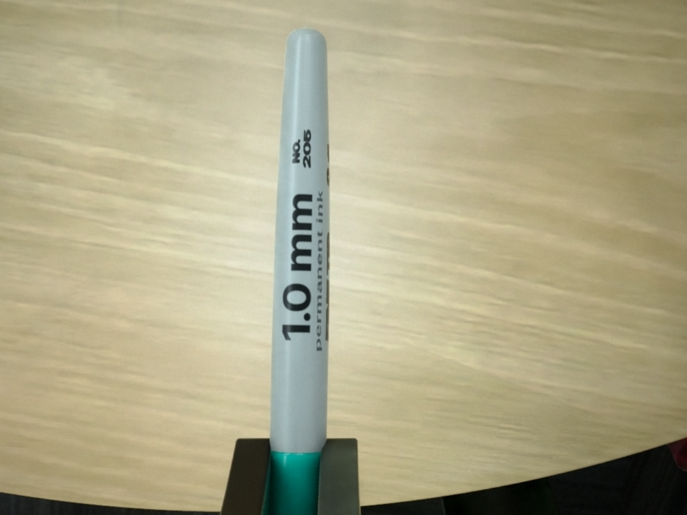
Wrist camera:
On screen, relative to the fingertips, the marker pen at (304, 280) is higher.
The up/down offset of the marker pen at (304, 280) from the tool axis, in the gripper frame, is 1.6 in up.
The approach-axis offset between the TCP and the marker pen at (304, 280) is 0.3 in.
